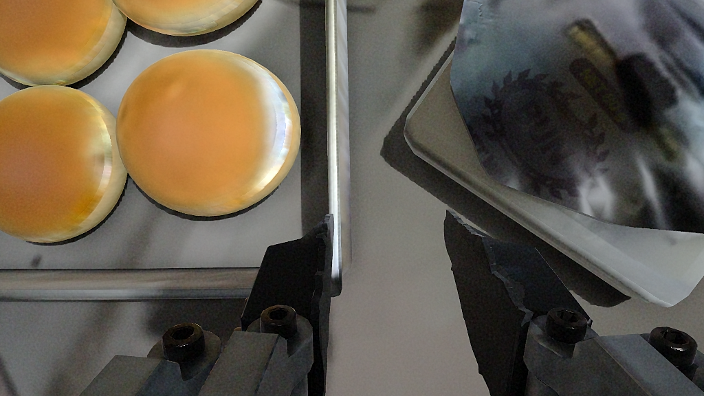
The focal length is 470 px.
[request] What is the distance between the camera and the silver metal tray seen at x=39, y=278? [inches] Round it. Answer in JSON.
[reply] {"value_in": 11}
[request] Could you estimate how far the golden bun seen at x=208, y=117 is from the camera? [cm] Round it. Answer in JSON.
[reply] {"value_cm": 26}
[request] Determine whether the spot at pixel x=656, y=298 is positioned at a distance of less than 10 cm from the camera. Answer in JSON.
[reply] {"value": false}
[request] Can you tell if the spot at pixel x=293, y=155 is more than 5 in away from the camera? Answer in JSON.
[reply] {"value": true}
